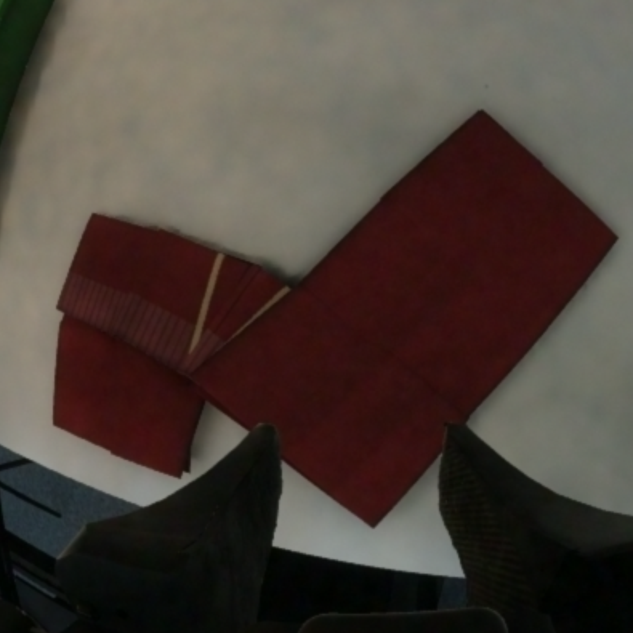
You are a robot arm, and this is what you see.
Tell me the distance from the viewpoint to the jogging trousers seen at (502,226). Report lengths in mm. 241
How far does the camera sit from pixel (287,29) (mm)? 285
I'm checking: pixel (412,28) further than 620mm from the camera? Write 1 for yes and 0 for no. 0
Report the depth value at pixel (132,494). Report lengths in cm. 31.5
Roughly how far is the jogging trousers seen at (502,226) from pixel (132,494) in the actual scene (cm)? 33.3
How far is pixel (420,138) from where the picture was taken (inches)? 10.3
